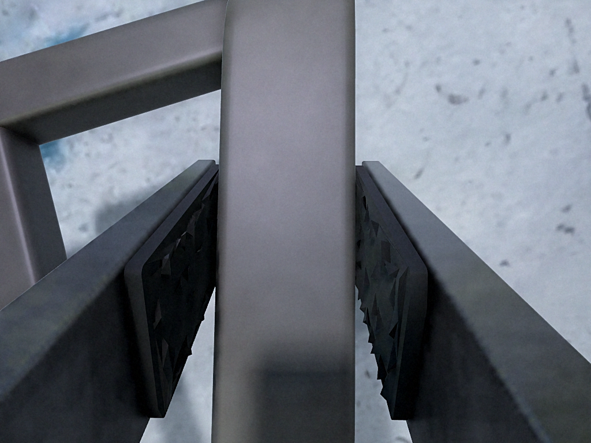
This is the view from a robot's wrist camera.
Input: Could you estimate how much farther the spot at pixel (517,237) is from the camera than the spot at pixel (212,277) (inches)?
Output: 3.3
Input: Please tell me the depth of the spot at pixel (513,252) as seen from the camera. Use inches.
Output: 6.5
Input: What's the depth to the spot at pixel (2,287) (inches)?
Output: 3.2
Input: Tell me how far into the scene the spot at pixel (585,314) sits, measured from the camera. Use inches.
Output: 6.6
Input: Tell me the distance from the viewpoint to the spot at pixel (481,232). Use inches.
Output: 6.4
